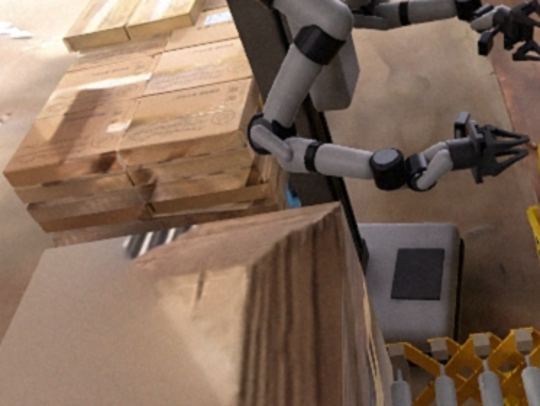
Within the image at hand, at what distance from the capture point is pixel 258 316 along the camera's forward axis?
3.528ft

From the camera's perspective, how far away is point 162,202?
2.358 m

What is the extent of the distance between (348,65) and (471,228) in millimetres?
1065

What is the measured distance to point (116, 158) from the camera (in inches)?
88.54

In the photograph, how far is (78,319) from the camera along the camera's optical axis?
1.198 metres

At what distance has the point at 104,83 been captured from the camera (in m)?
2.641

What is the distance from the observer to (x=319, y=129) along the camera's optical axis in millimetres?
1644

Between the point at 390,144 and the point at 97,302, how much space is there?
1.807 metres

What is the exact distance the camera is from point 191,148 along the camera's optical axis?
2188 millimetres

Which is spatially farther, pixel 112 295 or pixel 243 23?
pixel 243 23

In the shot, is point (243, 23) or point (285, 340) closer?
point (285, 340)

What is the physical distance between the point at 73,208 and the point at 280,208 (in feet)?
2.508

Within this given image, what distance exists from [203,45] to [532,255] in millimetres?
1518

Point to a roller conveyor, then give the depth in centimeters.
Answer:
(485, 377), 110.6 centimeters

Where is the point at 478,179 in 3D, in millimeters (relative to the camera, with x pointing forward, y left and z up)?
(1138, -380, 43)

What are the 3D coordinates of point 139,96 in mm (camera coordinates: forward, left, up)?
(2475, 501, 412)

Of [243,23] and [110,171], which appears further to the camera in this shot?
[110,171]

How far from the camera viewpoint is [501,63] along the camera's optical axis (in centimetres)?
171.0
